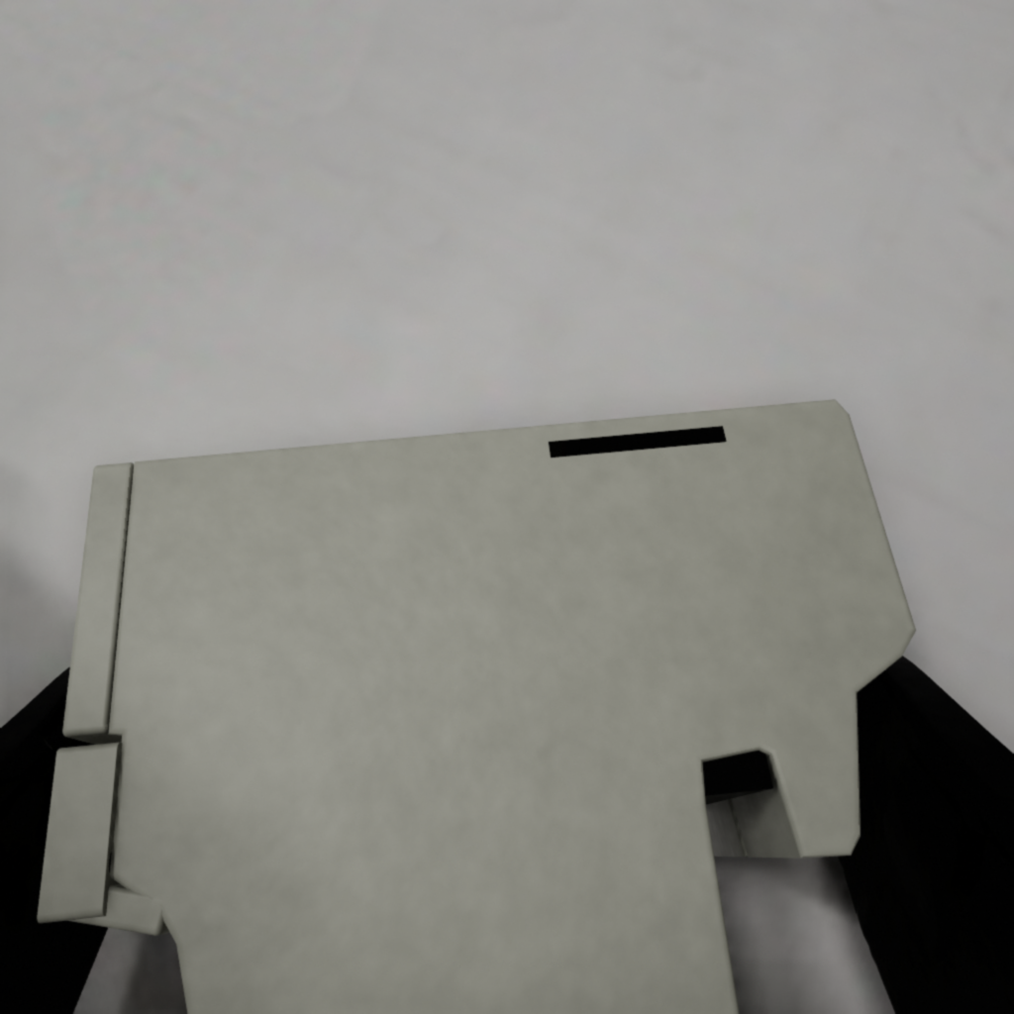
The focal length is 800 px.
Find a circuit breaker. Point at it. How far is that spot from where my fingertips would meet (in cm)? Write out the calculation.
Where the fingertips would meet: at (497, 693), depth: about 9.6 cm
Circuit breaker: at (289, 647), depth: about 7.3 cm
Forward = object depth - fingertip depth = 7.3 - 9.6 = -2.3 cm
Right of the fingertips: about -1.9 cm
Down from the fingertips: about -1.0 cm
Total distance = sqrt(forward^2 + right^2 + down^2) = sqrt((-2.3)^2 + (-1.9)^2 + (-1.0)^2) = 3.1 cm
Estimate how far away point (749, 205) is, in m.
0.140
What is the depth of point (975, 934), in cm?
6.7
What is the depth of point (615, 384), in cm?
12.8
